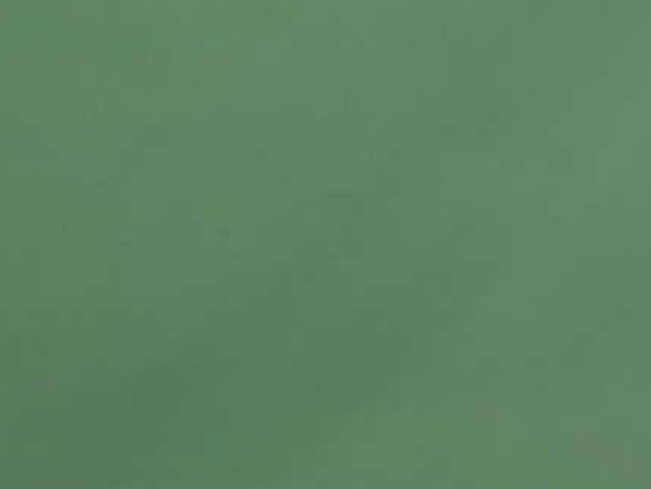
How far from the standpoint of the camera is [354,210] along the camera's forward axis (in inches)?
2.80

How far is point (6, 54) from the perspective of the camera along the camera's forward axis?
0.07 metres

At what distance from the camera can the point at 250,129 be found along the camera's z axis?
71 millimetres

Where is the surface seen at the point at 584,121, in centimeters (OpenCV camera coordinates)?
(0.8, -0.4, 7.1)

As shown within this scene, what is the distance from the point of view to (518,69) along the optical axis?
7.1 cm

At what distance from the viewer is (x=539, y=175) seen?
2.80 inches

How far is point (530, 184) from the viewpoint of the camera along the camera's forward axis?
0.233ft

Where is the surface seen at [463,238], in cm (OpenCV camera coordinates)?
(0.4, 0.0, 7.1)

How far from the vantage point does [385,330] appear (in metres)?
0.07

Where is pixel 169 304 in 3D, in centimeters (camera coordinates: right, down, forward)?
(-0.5, 0.2, 7.1)

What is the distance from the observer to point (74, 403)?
0.233ft

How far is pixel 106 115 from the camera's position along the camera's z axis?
0.234 ft
